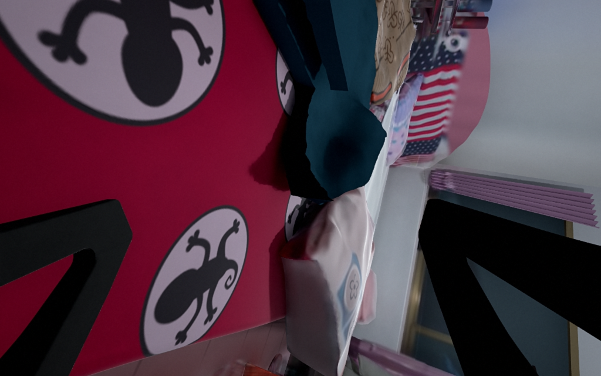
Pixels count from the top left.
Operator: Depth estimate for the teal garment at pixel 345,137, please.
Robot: Somewhere near 40.1 centimeters.
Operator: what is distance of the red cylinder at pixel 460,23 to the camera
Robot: Its depth is about 146.2 centimeters.
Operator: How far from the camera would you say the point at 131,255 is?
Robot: Somewhere near 15.5 centimeters.
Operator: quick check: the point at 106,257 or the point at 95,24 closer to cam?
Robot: Closer: the point at 106,257
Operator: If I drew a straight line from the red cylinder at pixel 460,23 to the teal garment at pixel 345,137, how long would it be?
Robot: It's about 156.7 centimeters.
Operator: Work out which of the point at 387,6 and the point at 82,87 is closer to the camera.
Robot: The closer one is the point at 82,87.
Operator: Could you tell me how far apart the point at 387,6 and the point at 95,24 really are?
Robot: Somewhere around 62.1 centimeters.
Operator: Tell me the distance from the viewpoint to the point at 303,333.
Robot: I'd say 42.9 centimeters.
